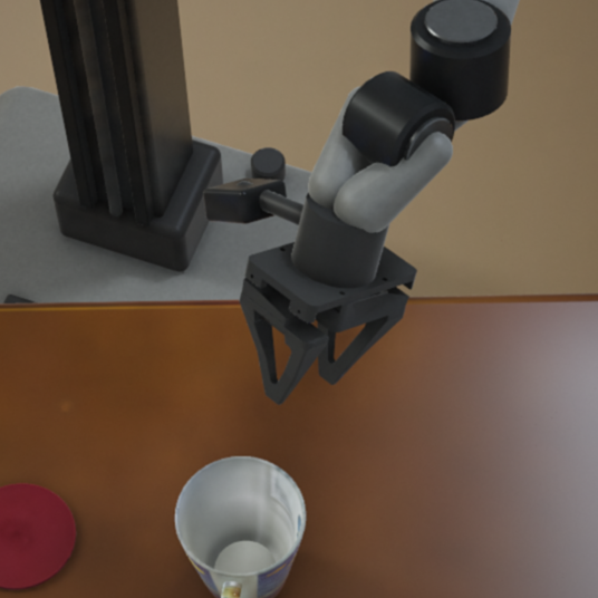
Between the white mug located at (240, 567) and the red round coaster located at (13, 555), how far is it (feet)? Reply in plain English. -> Around 0.6ft.
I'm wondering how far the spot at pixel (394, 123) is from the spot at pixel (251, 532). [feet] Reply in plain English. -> Straight line: 1.4ft.
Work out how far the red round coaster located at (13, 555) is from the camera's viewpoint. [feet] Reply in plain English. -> 5.3ft, roughly.
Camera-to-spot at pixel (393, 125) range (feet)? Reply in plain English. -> 4.4ft or so.
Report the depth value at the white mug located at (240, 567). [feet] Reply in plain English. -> That's 5.3ft.
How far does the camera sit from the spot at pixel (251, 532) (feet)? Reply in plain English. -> Maybe 5.3ft.
